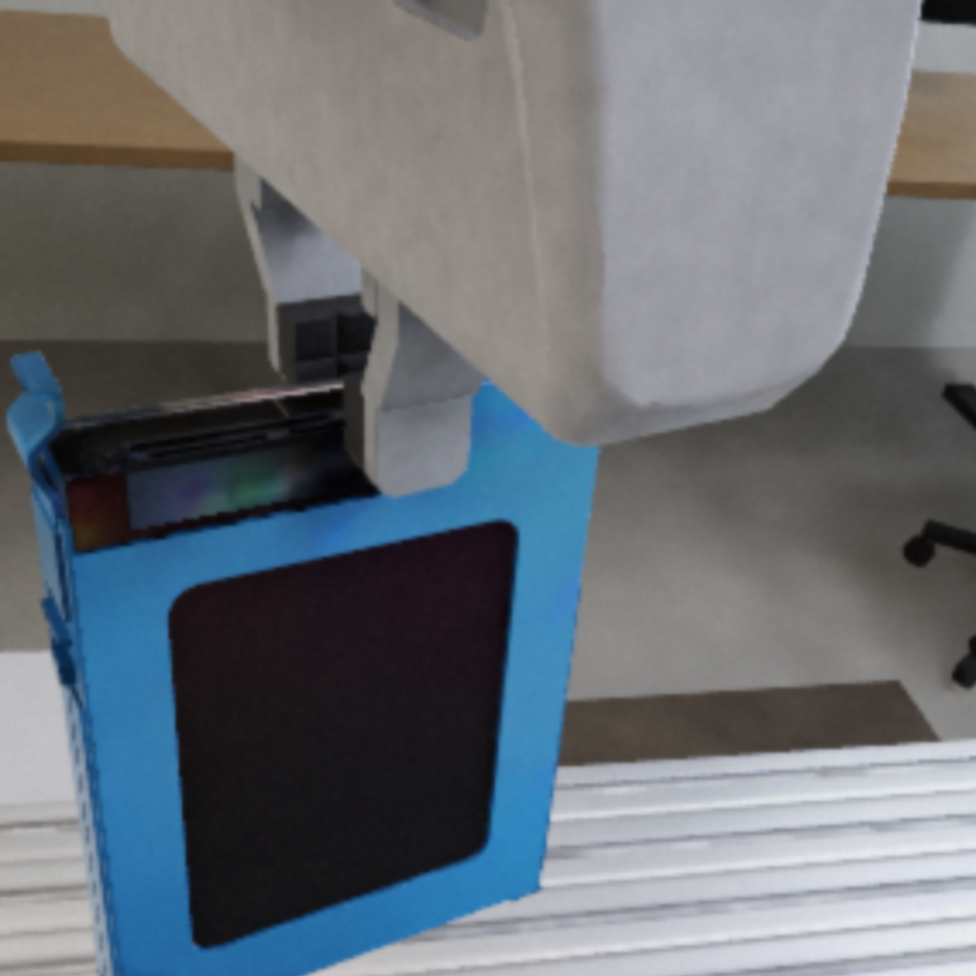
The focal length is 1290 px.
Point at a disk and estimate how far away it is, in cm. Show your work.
Pixel: (293, 634)
Endpoints: (62, 702), (576, 618)
Span in pixels = sqrt((576 - 62)^2 + (702 - 618)^2) = 521 px
Physical span ≈ 10.7 cm
Distance = focal length * physical span / span in pixels = 1290 * 10.7 / 521 = 26.5 cm
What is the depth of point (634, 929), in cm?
58.3
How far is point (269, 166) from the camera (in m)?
0.20
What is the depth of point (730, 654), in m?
2.14
